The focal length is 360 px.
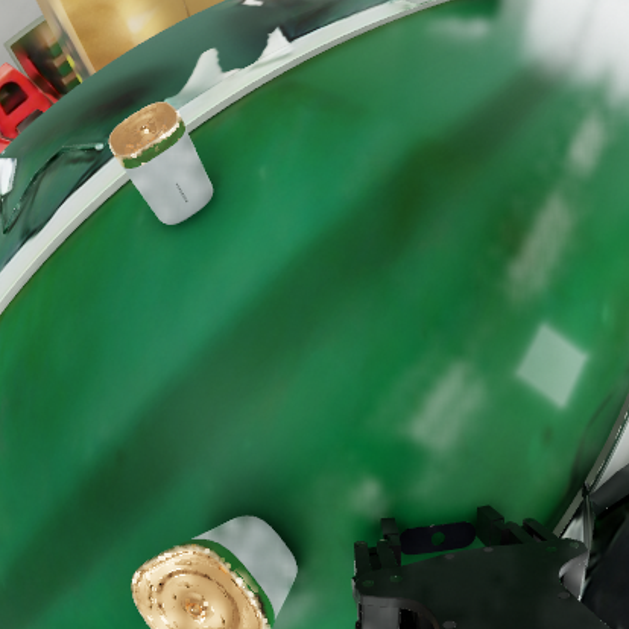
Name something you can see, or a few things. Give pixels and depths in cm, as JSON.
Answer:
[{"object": "white canister", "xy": [157, 157], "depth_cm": 19.2}]

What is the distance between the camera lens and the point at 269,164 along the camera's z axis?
263 millimetres

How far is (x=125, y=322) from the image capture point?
0.224 meters

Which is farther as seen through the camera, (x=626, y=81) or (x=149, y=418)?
(x=626, y=81)

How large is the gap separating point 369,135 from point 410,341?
0.174m

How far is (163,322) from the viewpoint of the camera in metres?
0.221

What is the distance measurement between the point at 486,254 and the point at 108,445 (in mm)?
275

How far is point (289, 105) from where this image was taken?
292 millimetres

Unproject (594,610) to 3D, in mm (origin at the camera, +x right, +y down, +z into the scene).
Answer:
(141, 157, 100)

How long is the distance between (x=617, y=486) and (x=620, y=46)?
2.389 feet

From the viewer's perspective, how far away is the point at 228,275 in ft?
0.752

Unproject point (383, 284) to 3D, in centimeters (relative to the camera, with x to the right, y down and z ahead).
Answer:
(4.2, -1.8, 21.6)

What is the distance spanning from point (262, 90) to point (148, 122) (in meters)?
0.156

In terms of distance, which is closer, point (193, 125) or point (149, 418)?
point (149, 418)

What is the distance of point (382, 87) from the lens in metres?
0.293

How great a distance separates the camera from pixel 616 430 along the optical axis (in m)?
0.159

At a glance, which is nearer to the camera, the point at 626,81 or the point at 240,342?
the point at 240,342

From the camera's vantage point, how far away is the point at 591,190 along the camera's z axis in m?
0.230
